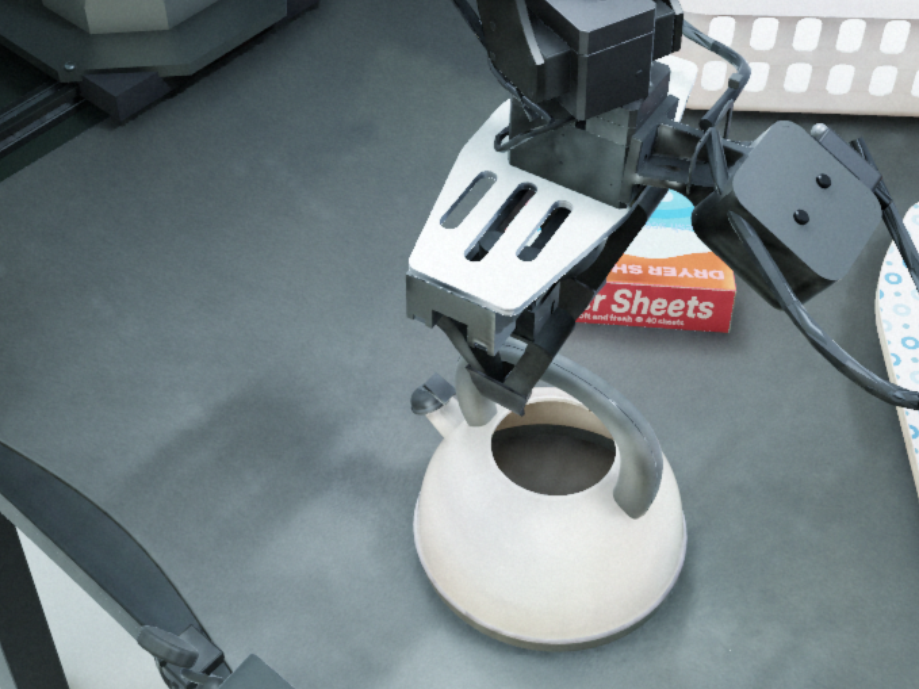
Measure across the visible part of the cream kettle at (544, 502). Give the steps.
Real size ≈ 11.9 cm
Opposite edges: (415, 506), (680, 499)
Apparent size = √((680 − 415)² + (506 − 499)²) = 265 px
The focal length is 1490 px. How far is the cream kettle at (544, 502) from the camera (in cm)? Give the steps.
Distance = focal length × real size / apparent size = 1490 × 11.9 / 265 = 66.9 cm
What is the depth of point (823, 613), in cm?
67.0
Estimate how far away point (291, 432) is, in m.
0.763
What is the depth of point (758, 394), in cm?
76.7
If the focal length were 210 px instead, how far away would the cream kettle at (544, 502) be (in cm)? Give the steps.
Distance = focal length × real size / apparent size = 210 × 11.9 / 265 = 9.4 cm
